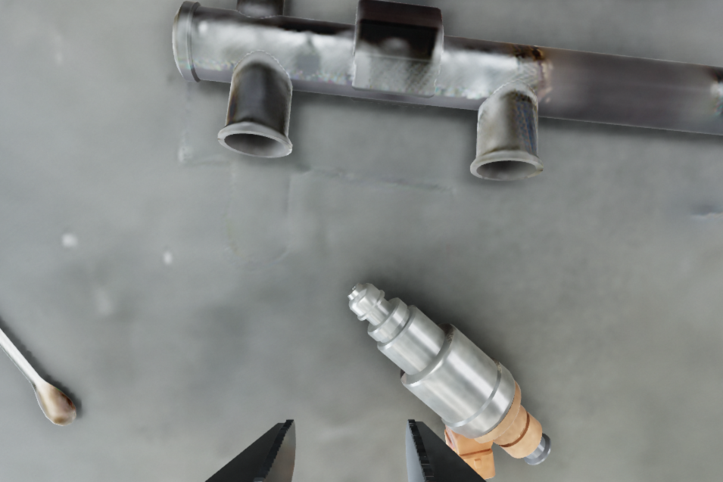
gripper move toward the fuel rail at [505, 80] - right: 1.5 inches, up: 2.6 inches, forward: 2.0 inches
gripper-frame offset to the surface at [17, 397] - left: 4.2 inches, down: 1.1 inches, forward: 2.7 inches
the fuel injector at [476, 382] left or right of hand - right
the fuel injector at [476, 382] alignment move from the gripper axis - right: 1.3 inches, down: 0.6 inches
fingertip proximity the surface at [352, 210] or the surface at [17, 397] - the surface at [352, 210]
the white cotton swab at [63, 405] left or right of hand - left
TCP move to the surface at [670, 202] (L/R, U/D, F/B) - right: 3.9 inches, up: 1.3 inches, forward: 3.0 inches
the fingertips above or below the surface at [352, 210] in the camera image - below
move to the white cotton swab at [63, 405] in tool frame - left: 3.5 inches, down: 1.1 inches, forward: 2.5 inches
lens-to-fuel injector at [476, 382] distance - 5.0 inches
